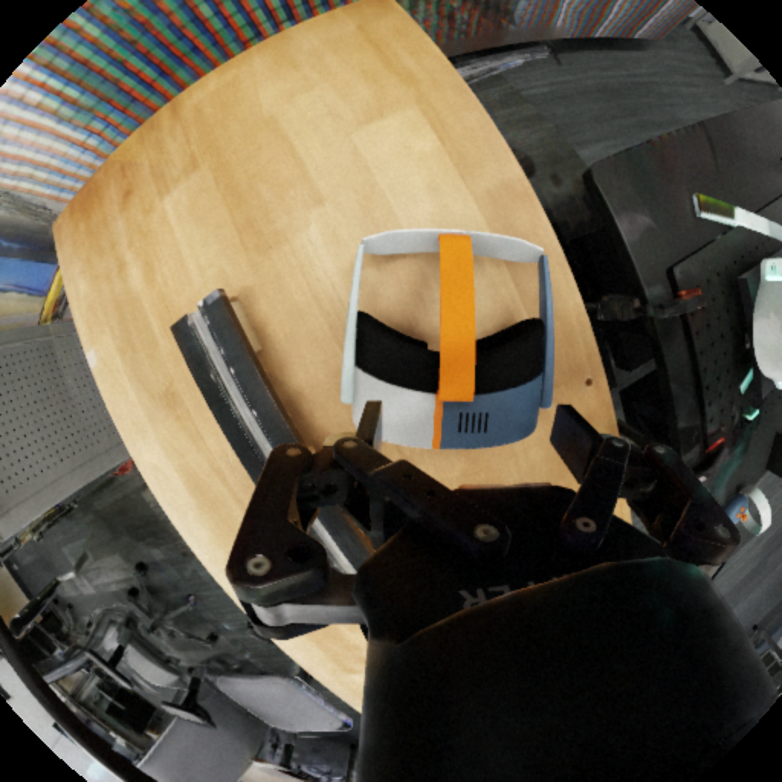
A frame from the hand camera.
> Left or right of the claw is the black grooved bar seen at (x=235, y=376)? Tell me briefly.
Should be left.
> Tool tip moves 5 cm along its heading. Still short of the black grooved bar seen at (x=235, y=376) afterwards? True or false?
true
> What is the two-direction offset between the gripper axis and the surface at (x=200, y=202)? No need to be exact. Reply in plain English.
Needs 26 cm left and 16 cm up to point at the surface at (x=200, y=202).
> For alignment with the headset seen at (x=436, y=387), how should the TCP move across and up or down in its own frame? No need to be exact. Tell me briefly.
It's 1 cm left and 2 cm down.
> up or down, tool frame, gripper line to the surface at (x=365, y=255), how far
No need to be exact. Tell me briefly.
Roughly 8 cm up.
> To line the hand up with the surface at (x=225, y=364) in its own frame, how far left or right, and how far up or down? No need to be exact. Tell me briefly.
Move 19 cm left and 1 cm down.
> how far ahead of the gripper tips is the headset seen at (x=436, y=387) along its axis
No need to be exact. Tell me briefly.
The headset is 8 cm ahead.
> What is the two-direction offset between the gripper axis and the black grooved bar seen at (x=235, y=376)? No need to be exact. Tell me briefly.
Move 18 cm left and 2 cm down.
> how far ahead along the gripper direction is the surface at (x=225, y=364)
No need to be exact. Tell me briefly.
11 cm.
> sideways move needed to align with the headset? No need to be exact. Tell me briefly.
Close to 1 cm left.
